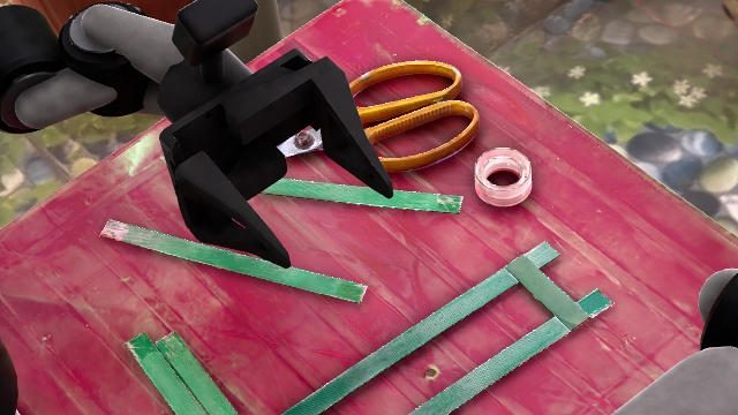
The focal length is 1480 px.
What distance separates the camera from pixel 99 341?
3.227 feet

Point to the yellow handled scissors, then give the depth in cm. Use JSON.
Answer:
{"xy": [441, 102], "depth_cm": 107.8}

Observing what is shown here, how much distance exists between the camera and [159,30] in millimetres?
896

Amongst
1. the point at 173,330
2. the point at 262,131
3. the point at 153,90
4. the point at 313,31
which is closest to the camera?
the point at 262,131

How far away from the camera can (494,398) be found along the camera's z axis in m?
0.922

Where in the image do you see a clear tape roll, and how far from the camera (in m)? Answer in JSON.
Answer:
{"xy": [510, 159], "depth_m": 1.025}

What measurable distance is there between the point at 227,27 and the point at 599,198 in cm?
32.6

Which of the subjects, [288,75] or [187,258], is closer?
[288,75]

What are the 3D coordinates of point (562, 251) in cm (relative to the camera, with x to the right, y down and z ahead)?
(12.9, 3.0, 98.8)

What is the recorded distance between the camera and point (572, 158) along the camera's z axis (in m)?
1.038

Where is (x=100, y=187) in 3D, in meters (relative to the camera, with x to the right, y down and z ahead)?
(-0.194, -0.015, 1.071)

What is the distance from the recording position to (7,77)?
89.7 centimetres

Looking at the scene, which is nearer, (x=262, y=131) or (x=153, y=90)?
(x=262, y=131)

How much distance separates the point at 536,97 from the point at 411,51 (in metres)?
0.107

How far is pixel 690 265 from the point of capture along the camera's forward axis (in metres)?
0.969

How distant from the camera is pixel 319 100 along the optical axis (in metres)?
0.871

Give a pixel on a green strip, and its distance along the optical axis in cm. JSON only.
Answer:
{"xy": [130, 234], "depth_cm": 103.6}

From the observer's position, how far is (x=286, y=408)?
93.4 cm

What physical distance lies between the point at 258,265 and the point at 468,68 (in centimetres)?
22.9

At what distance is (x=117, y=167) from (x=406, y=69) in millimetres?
225
